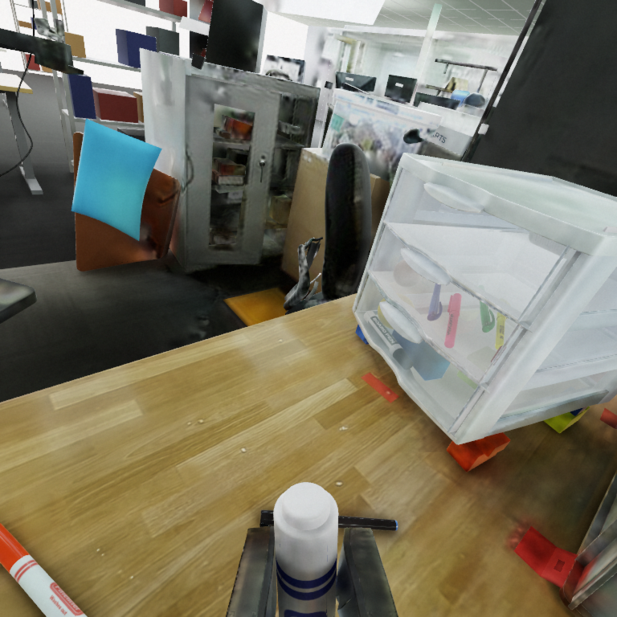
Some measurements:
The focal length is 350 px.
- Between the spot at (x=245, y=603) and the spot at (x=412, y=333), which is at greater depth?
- Farther: the spot at (x=412, y=333)
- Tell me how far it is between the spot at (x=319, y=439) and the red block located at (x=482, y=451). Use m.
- Somewhere around 0.194 meters.
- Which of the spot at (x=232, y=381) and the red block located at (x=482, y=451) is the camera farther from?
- The spot at (x=232, y=381) is deeper.
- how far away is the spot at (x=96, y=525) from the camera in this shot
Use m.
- About 0.306 meters.
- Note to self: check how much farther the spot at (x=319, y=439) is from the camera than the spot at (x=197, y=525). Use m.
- The spot at (x=319, y=439) is 0.103 meters farther back.
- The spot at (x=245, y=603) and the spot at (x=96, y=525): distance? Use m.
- It comes to 0.326 meters.
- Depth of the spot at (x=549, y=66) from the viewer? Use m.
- Depth: 1.058 meters.
